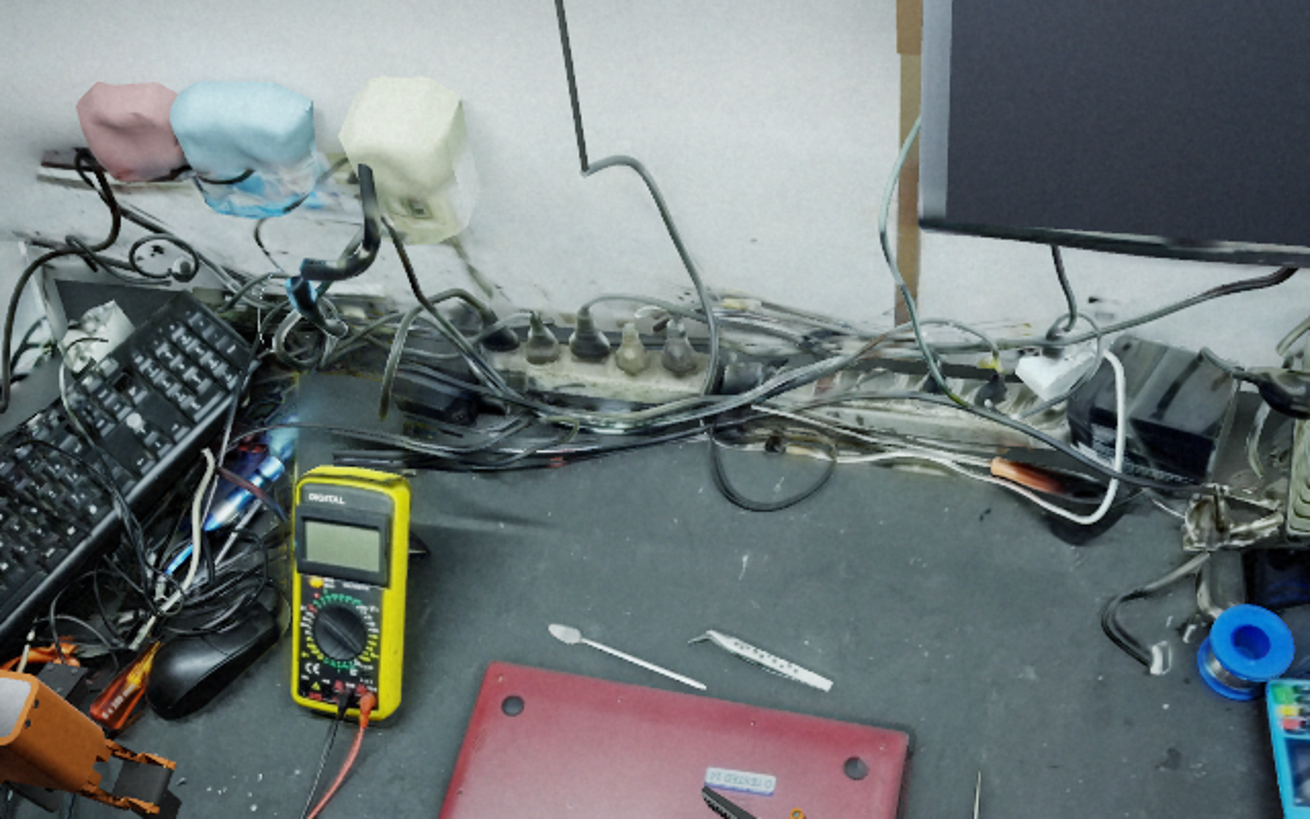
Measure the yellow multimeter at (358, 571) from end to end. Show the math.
Actual span ≈ 20.3 cm
Edge pixels: (355, 716), (361, 469)
Span in the image = sqrt((361 - 355)^2 + (716 - 469)^2) = 247 px
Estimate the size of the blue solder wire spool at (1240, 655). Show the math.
Actual span ≈ 7.5 cm
Edge pixels: (1212, 689), (1276, 614)
Span in the image = sqrt((1276 - 1212)^2 + (689 - 614)^2) = 99 px
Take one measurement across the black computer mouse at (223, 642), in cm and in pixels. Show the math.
Actual span ≈ 13.9 cm
Edge pixels: (147, 704), (283, 595)
Span in the image = sqrt((283 - 147)^2 + (704 - 595)^2) = 174 px
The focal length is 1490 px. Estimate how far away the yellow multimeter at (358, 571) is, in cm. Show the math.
Depth = focal length * actual span / span in the image = 1490 * 20.3 / 247 = 122.5 cm
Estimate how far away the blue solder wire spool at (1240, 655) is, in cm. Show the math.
Depth = focal length * actual span / span in the image = 1490 * 7.5 / 99 = 112.9 cm
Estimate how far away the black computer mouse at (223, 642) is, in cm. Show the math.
Depth = focal length * actual span / span in the image = 1490 * 13.9 / 174 = 119.0 cm
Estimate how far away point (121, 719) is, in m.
1.238
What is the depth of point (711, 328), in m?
1.282
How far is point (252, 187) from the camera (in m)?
1.262
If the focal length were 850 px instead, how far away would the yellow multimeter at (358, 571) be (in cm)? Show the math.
Depth = focal length * actual span / span in the image = 850 * 20.3 / 247 = 69.9 cm
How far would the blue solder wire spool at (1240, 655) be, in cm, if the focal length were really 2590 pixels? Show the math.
Depth = focal length * actual span / span in the image = 2590 * 7.5 / 99 = 196.2 cm
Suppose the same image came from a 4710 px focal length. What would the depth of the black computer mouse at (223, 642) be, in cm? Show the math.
Depth = focal length * actual span / span in the image = 4710 * 13.9 / 174 = 376.3 cm
